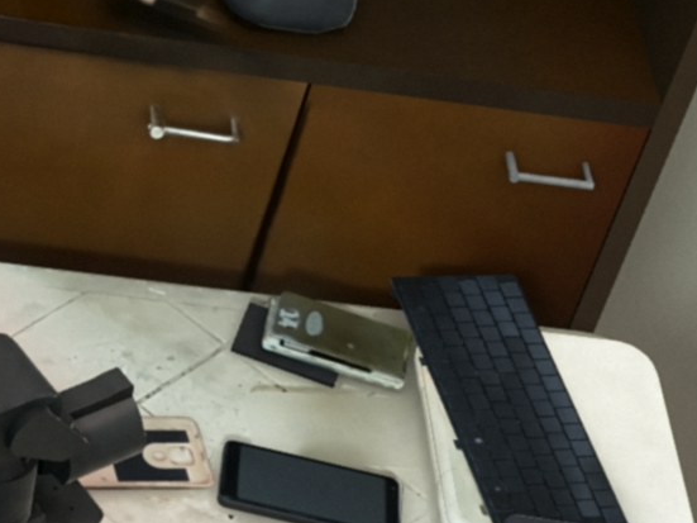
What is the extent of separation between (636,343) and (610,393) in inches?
32.25

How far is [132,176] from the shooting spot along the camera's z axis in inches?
117.88

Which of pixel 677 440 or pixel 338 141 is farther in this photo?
pixel 677 440

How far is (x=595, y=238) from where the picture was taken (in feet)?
10.194

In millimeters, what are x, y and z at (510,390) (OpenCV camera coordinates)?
(135, 108, 2901)

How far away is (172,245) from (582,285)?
380 mm

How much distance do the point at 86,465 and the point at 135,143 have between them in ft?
2.460

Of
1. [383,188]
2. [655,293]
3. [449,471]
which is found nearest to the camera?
[449,471]

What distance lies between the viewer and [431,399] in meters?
2.891

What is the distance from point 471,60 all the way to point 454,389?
0.298 metres

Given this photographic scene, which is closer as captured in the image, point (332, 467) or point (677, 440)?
point (332, 467)

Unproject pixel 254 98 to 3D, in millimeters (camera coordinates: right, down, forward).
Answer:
(-80, -139, 2951)

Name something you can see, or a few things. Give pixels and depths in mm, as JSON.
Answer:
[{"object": "white rounded slab", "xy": [605, 384], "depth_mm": 2947}, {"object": "metallic rectangular slab", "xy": [302, 355], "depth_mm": 2919}, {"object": "black laptop keyboard", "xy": [528, 466], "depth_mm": 2837}]

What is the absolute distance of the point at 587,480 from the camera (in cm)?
284.3

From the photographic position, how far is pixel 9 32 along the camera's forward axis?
287.2 cm

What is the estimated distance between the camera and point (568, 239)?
3104 mm

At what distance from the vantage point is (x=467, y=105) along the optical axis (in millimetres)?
2985

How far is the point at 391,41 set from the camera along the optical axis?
2.977 m
